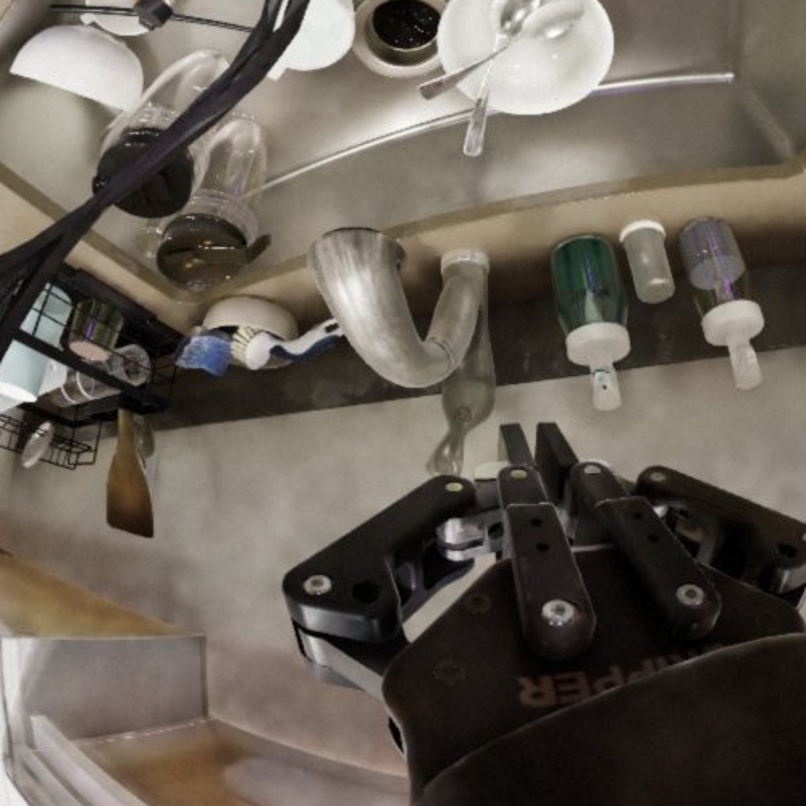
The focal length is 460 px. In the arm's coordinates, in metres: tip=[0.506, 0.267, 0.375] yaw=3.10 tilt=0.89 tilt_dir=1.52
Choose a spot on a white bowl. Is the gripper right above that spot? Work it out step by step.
White bowl: at (549, 16)
Where the gripper would land: (477, 9)
Error right in the picture ≈ 0.066 m
Error up in the picture ≈ -0.001 m
Picture right, in the arm's axes = (cos(yaw), sin(yaw)) = (cos(3.10), sin(3.10)) = (-0.999, 0.042)
Picture up, in the arm's axes = (-sin(yaw), cos(yaw)) = (-0.042, -0.999)
Move = error right * picture right + error up * picture up = 0.066 * (-0.999, 0.042) + (-0.001) * (-0.042, -0.999) = (-0.066, 0.004) m
Goal = tip + move = (0.506, 0.267) + (-0.066, 0.004) = (0.440, 0.271) m
Distance to move = sqrt((-0.066)^2 + 0.004^2) = 0.066 m
Lined up (within 0.02 m)? 0.066 >= 0.02, so no
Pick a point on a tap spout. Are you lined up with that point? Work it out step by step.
Tap spout: at (354, 252)
Where the gripper would land: (477, 9)
Error right in the picture ≈ -0.073 m
Error up in the picture ≈ -0.004 m
Picture right, in the arm's axes = (cos(yaw), sin(yaw)) = (cos(3.10), sin(3.10)) = (-0.999, 0.042)
Picture up, in the arm's axes = (-sin(yaw), cos(yaw)) = (-0.042, -0.999)
Move = error right * picture right + error up * picture up = -0.073 * (-0.999, 0.042) + (-0.004) * (-0.042, -0.999) = (0.073, 0.001) m
Goal = tip + move = (0.506, 0.267) + (0.073, 0.001) = (0.579, 0.268) m
Distance to move = sqrt(0.073^2 + 0.001^2) = 0.073 m
Lined up (within 0.02 m)? 0.073 >= 0.02, so no
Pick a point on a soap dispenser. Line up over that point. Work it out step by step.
Soap dispenser: at (727, 273)
Where the gripper would land: (477, 9)
Error right in the picture ≈ 0.220 m
Error up in the picture ≈ -0.115 m
Picture right, in the arm's axes = (cos(yaw), sin(yaw)) = (cos(3.10), sin(3.10)) = (-0.999, 0.042)
Picture up, in the arm's axes = (-sin(yaw), cos(yaw)) = (-0.042, -0.999)
Move = error right * picture right + error up * picture up = 0.220 * (-0.999, 0.042) + (-0.115) * (-0.042, -0.999) = (-0.215, 0.124) m
Goal = tip + move = (0.506, 0.267) + (-0.215, 0.124) = (0.291, 0.391) m
Distance to move = sqrt((-0.215)^2 + 0.124^2) = 0.248 m
Lined up already (within 0.02 m)? 0.248 >= 0.02, so no
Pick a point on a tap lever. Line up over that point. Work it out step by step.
Tap lever: at (464, 394)
Where the gripper would land: (477, 9)
Error right in the picture ≈ -0.014 m
Error up in the picture ≈ -0.192 m
Picture right, in the arm's axes = (cos(yaw), sin(yaw)) = (cos(3.10), sin(3.10)) = (-0.999, 0.042)
Picture up, in the arm's axes = (-sin(yaw), cos(yaw)) = (-0.042, -0.999)
Move = error right * picture right + error up * picture up = -0.014 * (-0.999, 0.042) + (-0.192) * (-0.042, -0.999) = (0.022, 0.191) m
Goal = tip + move = (0.506, 0.267) + (0.022, 0.191) = (0.528, 0.458) m
Distance to move = sqrt(0.022^2 + 0.191^2) = 0.192 m
Lined up already (within 0.02 m)? 0.192 >= 0.02, so no
